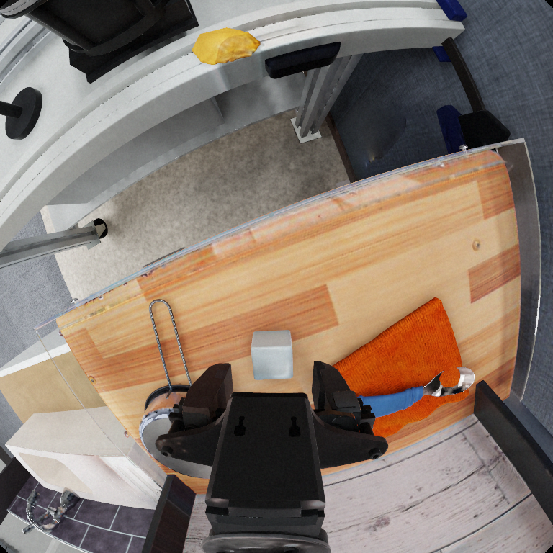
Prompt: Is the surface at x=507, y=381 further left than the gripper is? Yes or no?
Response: No.

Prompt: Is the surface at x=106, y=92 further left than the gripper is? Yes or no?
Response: Yes.

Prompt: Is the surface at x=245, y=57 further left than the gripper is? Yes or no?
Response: Yes.

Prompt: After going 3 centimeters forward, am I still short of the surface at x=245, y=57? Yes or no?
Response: No.

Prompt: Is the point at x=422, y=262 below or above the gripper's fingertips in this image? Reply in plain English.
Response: The point at x=422, y=262 appears above the gripper's fingertips in the image.

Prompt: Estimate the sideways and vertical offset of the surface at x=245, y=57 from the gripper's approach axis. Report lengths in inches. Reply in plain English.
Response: Aligning the claw with the surface at x=245, y=57 in the end effector's frame takes 0.7 inches to the left and 7.9 inches up.

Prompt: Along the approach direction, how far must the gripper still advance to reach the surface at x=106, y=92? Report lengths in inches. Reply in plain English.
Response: The axial distance from the jaws to the surface at x=106, y=92 is 0.7 inches.

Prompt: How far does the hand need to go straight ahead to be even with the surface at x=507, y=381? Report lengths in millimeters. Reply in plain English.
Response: The forward offset of the surface at x=507, y=381 from the gripper's fingertips along the approach axis is 27 millimeters.

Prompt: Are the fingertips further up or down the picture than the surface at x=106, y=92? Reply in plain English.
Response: The fingertips are further down in the picture.

